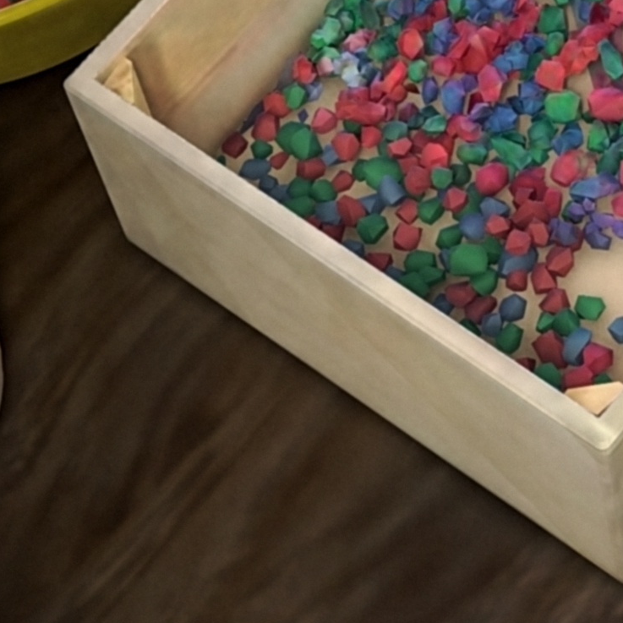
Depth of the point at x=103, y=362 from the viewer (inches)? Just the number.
27.1
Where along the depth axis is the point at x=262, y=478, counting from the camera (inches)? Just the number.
26.4
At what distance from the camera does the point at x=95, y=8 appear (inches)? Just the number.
26.6
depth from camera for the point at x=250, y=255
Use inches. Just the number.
25.5
